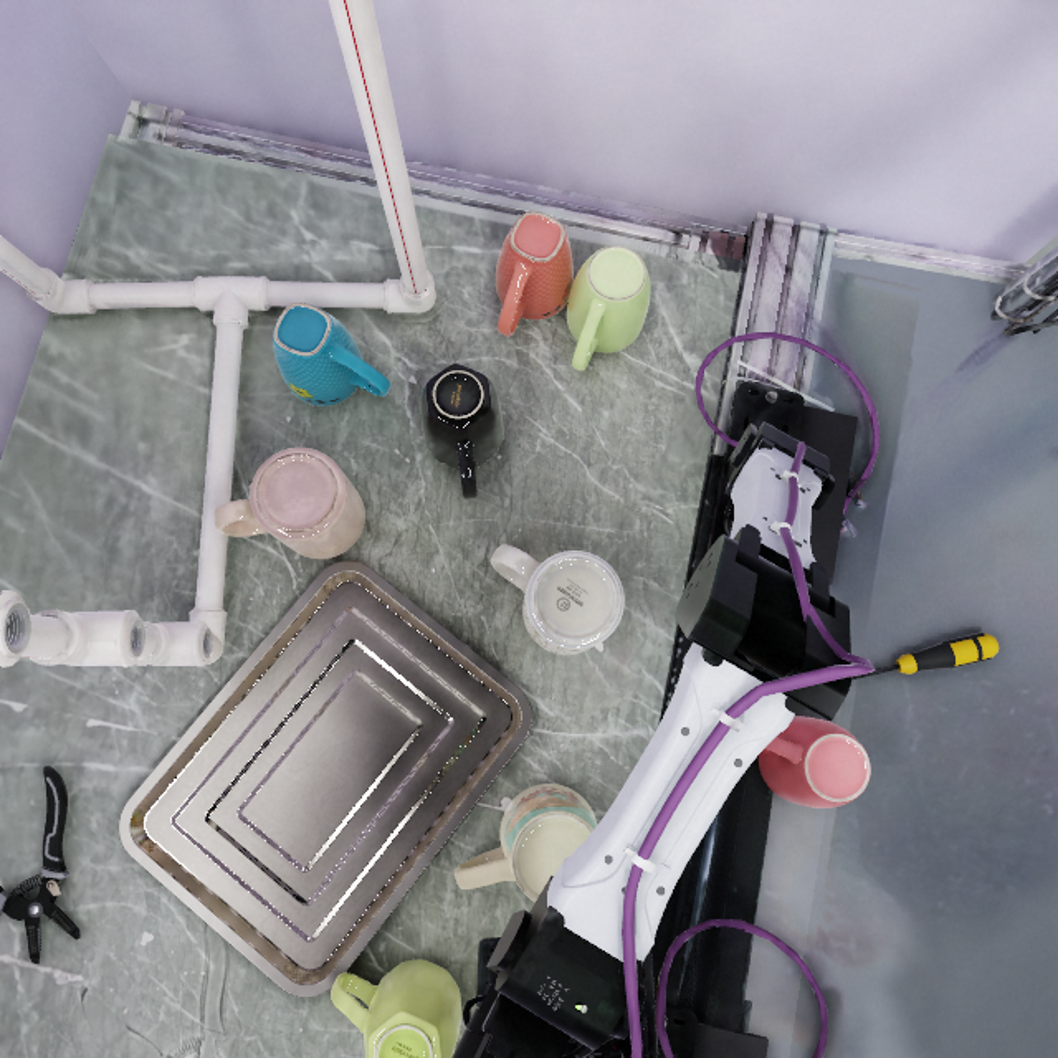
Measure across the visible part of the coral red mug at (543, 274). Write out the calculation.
Real span ≈ 7.9 cm
Edge pixels: (495, 274), (573, 274)
Apparent span = 573 - 495 = 78 px
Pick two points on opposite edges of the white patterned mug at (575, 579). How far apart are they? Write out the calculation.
Real span ≈ 8.9 cm
Edge pixels: (522, 609), (606, 563)
Apparent span = sqrt((606 - 522)^2 + (609 - 563)^2) = 96 px
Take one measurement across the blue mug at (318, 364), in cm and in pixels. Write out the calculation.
Real span ≈ 8.5 cm
Edge pixels: (289, 390), (352, 337)
Apparent span = sqrt((352 - 289)^2 + (390 - 337)^2) = 82 px
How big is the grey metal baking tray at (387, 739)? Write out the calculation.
Real span ≈ 34.7 cm
Edge pixels: (206, 922), (451, 632)
Apparent span = sqrt((451 - 206)^2 + (922 - 632)^2) = 380 px
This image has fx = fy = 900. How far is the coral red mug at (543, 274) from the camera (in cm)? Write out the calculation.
Depth = focal length * real span / apparent span = 900 * 7.9 / 78 = 91.2 cm
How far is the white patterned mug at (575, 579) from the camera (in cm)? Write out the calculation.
Depth = focal length * real span / apparent span = 900 * 8.9 / 96 = 83.4 cm
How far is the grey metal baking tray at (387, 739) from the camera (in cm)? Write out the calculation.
Depth = focal length * real span / apparent span = 900 * 34.7 / 380 = 82.2 cm
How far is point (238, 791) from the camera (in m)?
0.863
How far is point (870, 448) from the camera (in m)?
0.943
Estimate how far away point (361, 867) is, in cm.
85.3
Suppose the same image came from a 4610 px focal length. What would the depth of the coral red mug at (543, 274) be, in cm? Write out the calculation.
Depth = focal length * real span / apparent span = 4610 * 7.9 / 78 = 466.9 cm
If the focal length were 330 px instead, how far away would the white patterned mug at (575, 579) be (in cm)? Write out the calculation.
Depth = focal length * real span / apparent span = 330 * 8.9 / 96 = 30.6 cm
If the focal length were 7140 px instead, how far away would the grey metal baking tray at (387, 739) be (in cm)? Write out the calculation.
Depth = focal length * real span / apparent span = 7140 * 34.7 / 380 = 652.0 cm
